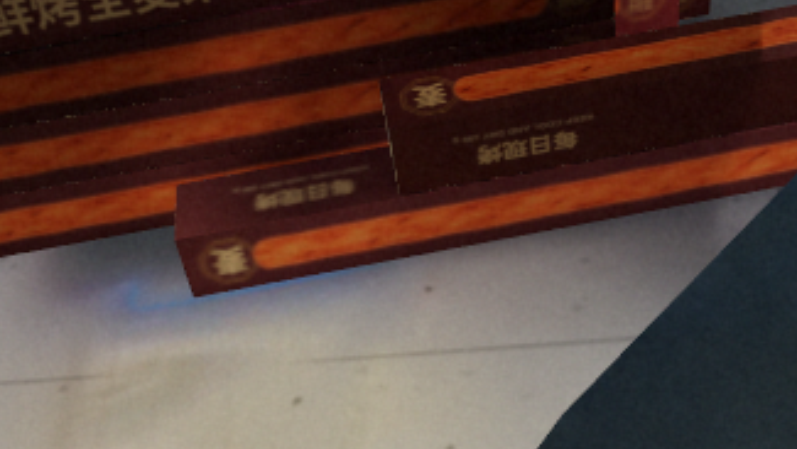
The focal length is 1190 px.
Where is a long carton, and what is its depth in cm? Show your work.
Pixel: (739, 92)
Edges: (686, 25), (706, 137)
Apparent span = √((706 − 686)² + (137 − 25)²) = 114 px
Actual span ≈ 8.0 cm
Depth = focal length × actual span ÷ apparent span = 1190 × 8.0 ÷ 114 = 83.5 cm
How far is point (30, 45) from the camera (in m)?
0.793
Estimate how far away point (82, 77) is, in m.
0.810
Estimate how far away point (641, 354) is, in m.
0.438
